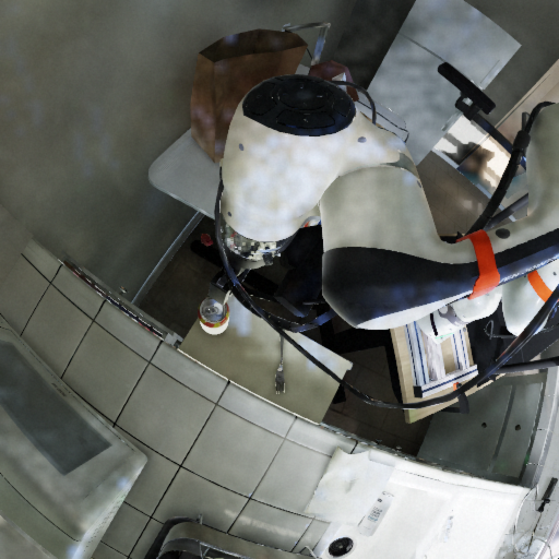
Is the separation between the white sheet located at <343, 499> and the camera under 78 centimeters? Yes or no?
Yes
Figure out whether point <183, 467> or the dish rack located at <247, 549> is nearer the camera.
dish rack located at <247, 549>
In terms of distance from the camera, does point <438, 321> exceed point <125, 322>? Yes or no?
Yes
